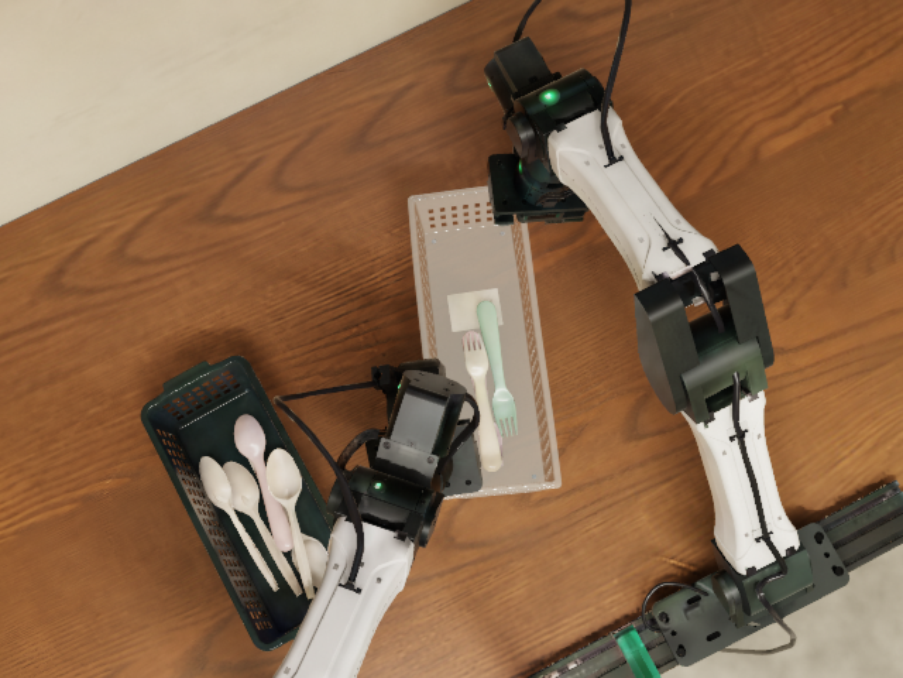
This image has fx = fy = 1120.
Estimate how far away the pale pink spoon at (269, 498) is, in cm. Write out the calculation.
Real span ≈ 16.0 cm
Opposite edges: (242, 415), (287, 550)
Apparent span = √((287 - 242)² + (550 - 415)²) = 142 px
Depth = focal length · real span / apparent span = 1120 · 16.0 / 142 = 126.2 cm
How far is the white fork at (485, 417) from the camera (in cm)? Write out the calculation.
Real span ≈ 13.7 cm
Opposite edges: (474, 350), (494, 471)
Apparent span = √((494 - 474)² + (471 - 350)²) = 123 px
Depth = focal length · real span / apparent span = 1120 · 13.7 / 123 = 124.7 cm
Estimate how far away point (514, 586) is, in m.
1.21
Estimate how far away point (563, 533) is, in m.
1.22
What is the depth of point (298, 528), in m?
1.21
